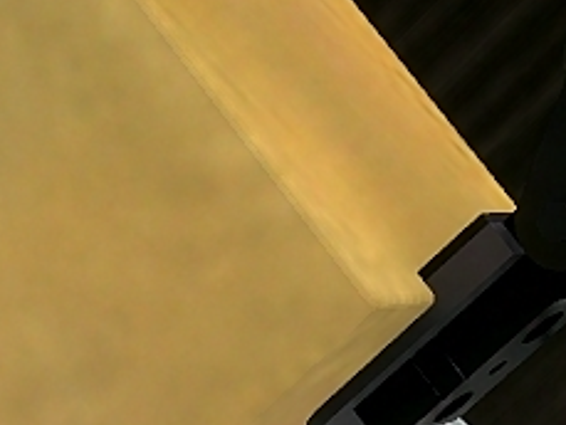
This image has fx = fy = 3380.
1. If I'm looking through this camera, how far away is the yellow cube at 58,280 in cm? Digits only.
42.4
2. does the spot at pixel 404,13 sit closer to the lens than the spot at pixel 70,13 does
Nope
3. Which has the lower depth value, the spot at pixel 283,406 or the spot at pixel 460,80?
spot at pixel 283,406
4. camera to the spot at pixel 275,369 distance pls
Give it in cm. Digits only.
41.1
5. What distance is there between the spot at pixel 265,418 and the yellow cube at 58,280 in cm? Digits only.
3.2
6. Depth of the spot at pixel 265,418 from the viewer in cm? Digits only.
41.6
